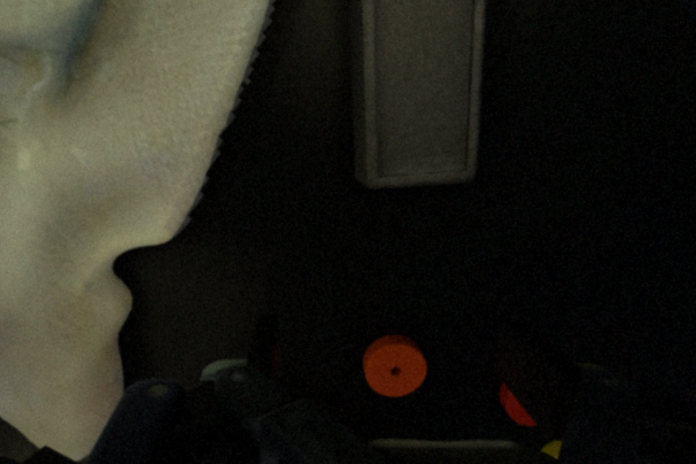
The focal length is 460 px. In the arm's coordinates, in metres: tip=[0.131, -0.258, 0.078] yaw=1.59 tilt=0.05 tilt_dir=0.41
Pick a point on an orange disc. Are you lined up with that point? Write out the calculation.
Orange disc: pixel (400, 358)
Going straight down, the gripper lands at: (357, 257)
Gap right in the picture ≈ 0.024 m
Gap up in the picture ≈ -0.053 m
Picture right, in the arm's axes = (cos(yaw), sin(yaw)) = (cos(1.59), sin(1.59)) = (-0.019, 1.000)
Picture up, in the arm's axes = (-sin(yaw), cos(yaw)) = (-1.000, -0.019)
Move = gap right × picture right + gap up × picture up = 0.024 × (-0.019, 1.000) + (-0.053) × (-1.000, -0.019) = (0.053, 0.025) m
Target = tip + move = (0.131, -0.258) + (0.053, 0.025) = (0.184, -0.233) m
Length of the move = √(0.053² + 0.025²) = 0.059 m
Lined up (within 0.02 m)? 0.059 ≥ 0.02, so no
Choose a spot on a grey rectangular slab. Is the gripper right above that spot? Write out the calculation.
Grey rectangular slab: pixel (418, 35)
Going straight down, the gripper lands at: (357, 257)
Gap right in the picture ≈ 0.016 m
Gap up in the picture ≈ 0.104 m
Picture right, in the arm's axes = (cos(yaw), sin(yaw)) = (cos(1.59), sin(1.59)) = (-0.019, 1.000)
Picture up, in the arm's axes = (-sin(yaw), cos(yaw)) = (-1.000, -0.019)
Move = gap right × picture right + gap up × picture up = 0.016 × (-0.019, 1.000) + 0.104 × (-1.000, -0.019) = (-0.104, 0.014) m
Target = tip + move = (0.131, -0.258) + (-0.104, 0.014) = (0.027, -0.244) m
Length of the move = √((-0.104)² + 0.014²) = 0.105 m
Lined up (within 0.02 m)? 0.105 ≥ 0.02, so no
